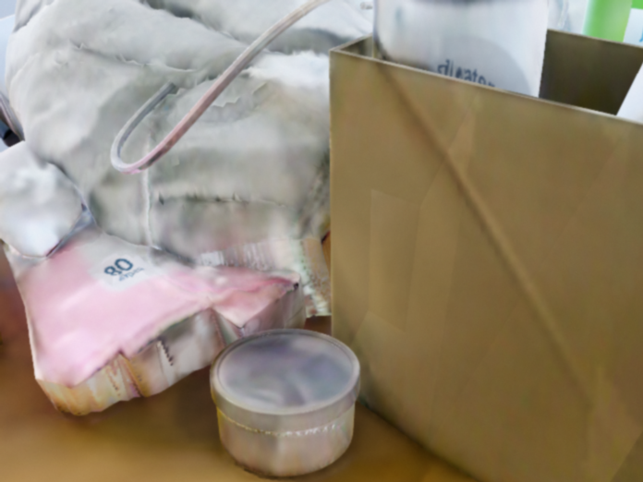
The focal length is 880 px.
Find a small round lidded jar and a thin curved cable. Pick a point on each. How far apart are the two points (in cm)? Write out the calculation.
Small round lidded jar: at (269, 445), depth ≈ 34.5 cm
Thin curved cable: at (303, 8), depth ≈ 30.0 cm
Gap across the image ≈ 15.9 cm
Depth gap = 34.5 − 30.0 = 4.5 cm
Total distance = √(gap across the image² + depth gap²) = √(15.9² + 4.5²) = 16.5 cm
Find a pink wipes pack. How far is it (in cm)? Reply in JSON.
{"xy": [169, 318], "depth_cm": 36.7}
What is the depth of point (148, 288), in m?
0.38
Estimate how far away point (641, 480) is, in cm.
30.4
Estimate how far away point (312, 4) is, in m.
0.31
